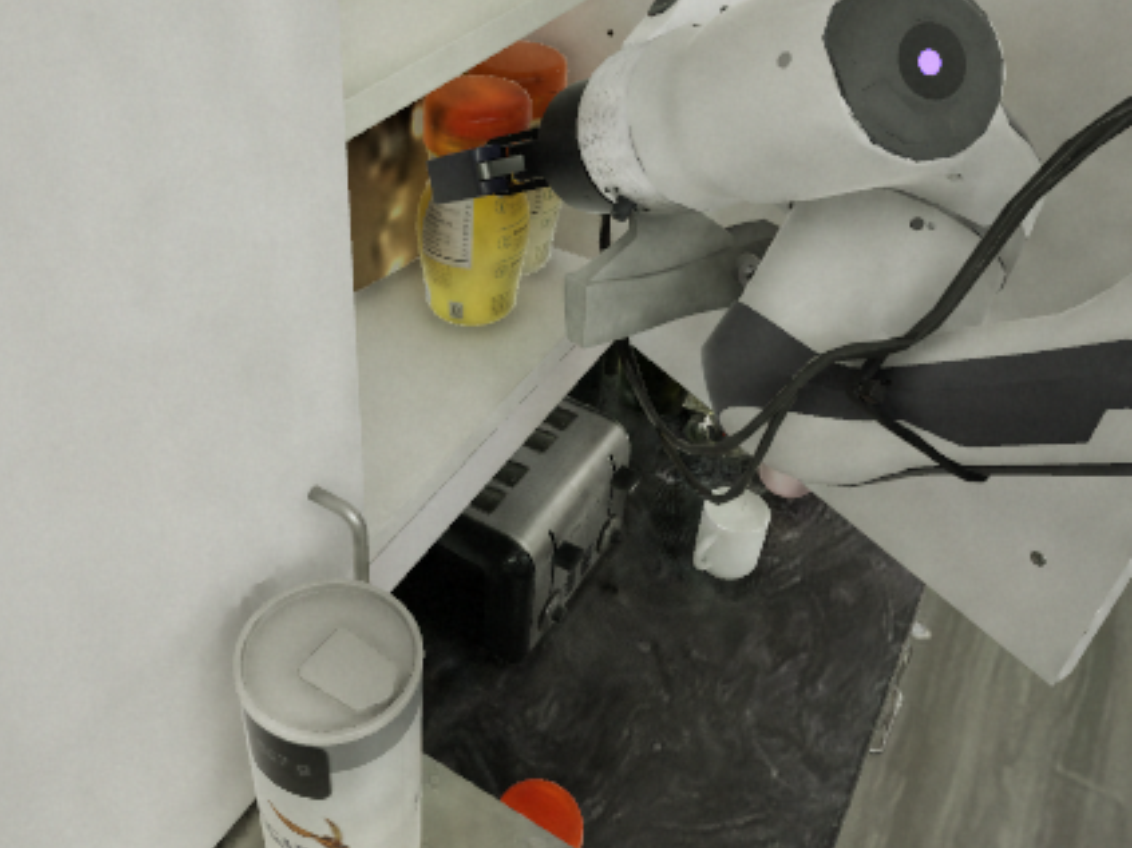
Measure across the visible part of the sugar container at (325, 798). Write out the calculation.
Physical span ~ 7.1 cm
Edges: (243, 716), (419, 716)
Span in pixels = 419 - 243 = 176 px
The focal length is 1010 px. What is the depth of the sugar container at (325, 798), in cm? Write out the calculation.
Depth = focal length * physical span / span in pixels = 1010 * 7.1 / 176 = 40.7 cm
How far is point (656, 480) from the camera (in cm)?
138.0
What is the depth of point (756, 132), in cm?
38.7
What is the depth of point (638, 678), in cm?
113.0
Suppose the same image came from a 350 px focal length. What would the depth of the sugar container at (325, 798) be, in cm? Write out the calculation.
Depth = focal length * physical span / span in pixels = 350 * 7.1 / 176 = 14.1 cm
